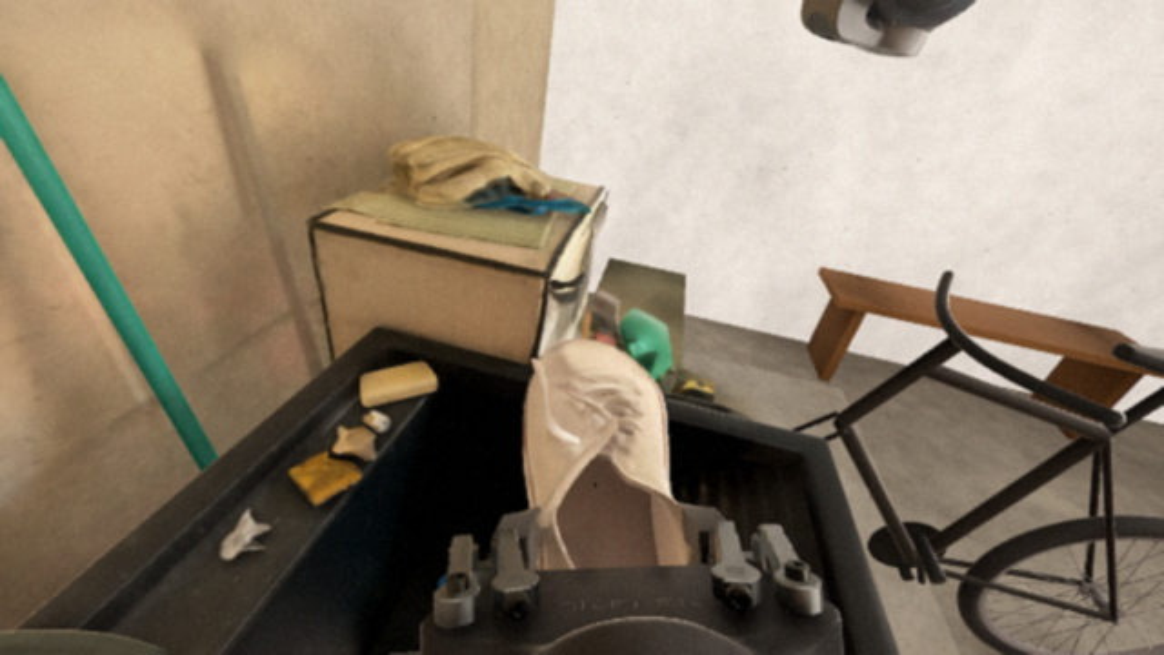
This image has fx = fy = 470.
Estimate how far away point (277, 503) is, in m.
0.44
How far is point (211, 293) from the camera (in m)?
0.72
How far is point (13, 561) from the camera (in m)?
0.55
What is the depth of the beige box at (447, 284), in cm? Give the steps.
True size ~ 37.5 cm
Opposite edges: (320, 299), (590, 269)
Size in the image = sqrt((590 - 320)**2 + (299 - 269)**2) = 272 px
Depth = focal length * true size / size in the image = 470 * 37.5 / 272 = 64.8 cm
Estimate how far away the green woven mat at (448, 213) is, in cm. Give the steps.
True size ~ 28.9 cm
Opposite edges: (352, 194), (547, 233)
Size in the image = sqrt((547 - 352)**2 + (233 - 194)**2) = 199 px
Depth = focal length * true size / size in the image = 470 * 28.9 / 199 = 68.3 cm
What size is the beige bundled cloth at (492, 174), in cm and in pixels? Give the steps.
True size ~ 27.5 cm
Opposite edges: (391, 168), (552, 178)
Size in the image = sqrt((552 - 391)**2 + (178 - 168)**2) = 161 px
